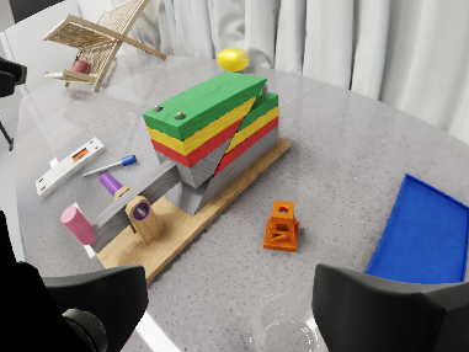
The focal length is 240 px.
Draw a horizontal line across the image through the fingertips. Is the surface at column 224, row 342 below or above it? below
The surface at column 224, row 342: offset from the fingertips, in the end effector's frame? left by 1.2 cm, down by 7.7 cm, forward by 5.7 cm
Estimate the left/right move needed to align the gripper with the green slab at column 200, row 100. left by 3.7 cm
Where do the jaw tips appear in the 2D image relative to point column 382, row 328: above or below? above
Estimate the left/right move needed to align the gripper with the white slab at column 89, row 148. left by 27.1 cm
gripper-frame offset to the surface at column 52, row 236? left by 25.0 cm, down by 2.1 cm, forward by 13.6 cm
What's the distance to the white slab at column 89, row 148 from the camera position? approx. 34.2 cm
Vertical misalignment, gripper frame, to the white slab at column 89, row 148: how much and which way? up by 10.6 cm
